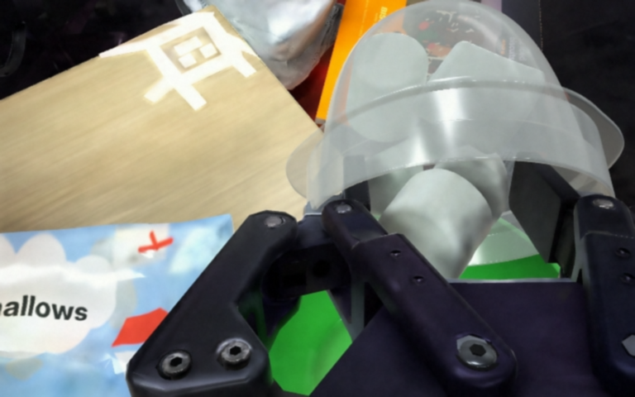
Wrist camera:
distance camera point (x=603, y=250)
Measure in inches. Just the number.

3.7

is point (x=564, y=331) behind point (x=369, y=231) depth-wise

Nope

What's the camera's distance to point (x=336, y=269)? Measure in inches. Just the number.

4.9

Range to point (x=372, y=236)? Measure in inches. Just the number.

4.1

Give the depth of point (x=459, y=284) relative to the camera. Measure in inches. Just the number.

3.9

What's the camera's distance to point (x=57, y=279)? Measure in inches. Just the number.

8.3

